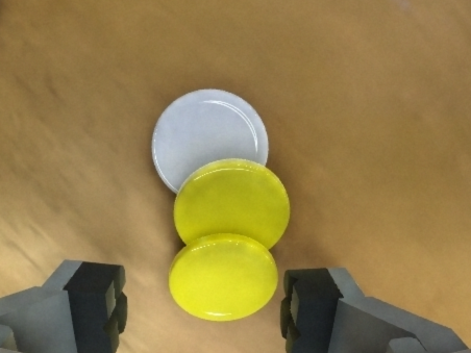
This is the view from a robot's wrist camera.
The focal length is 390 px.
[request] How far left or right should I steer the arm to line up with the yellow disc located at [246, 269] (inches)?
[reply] Measured sideways from the fingers, the position of the yellow disc located at [246, 269] is 0.4 in right.
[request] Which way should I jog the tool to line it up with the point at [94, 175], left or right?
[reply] To grasp the point at [94, 175], the jaws have to slide left.
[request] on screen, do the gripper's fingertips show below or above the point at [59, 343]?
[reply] The gripper's fingertips appear above the point at [59, 343] in the photo.
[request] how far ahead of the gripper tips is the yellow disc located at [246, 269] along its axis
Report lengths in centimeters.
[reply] The yellow disc located at [246, 269] lies ahead of the gripper tips, along the gripper axis, by 0.6 cm.
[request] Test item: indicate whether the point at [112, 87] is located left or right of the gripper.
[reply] Relative to my fingers, the point at [112, 87] is on my left.
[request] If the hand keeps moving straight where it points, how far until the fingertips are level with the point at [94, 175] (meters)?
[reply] Along the tool axis, the point at [94, 175] sits beyond the tool tip by 0.015 m.
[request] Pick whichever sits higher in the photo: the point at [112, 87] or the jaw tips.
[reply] The point at [112, 87] is higher in the photo.
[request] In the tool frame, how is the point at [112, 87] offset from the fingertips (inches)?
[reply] Measured from the fingertips in the gripper frame, the point at [112, 87] lies 1.0 in left, 2.0 in up and 0.6 in forward.
